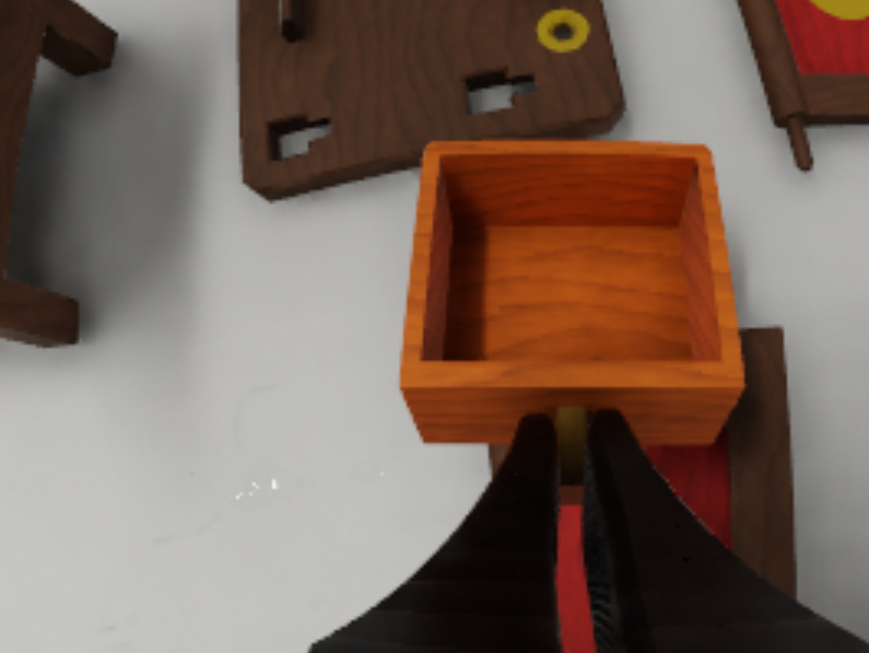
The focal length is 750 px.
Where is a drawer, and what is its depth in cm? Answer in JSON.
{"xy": [545, 231], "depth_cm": 15.1}
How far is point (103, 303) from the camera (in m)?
0.201
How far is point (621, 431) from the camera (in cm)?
11.1
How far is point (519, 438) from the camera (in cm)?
11.2
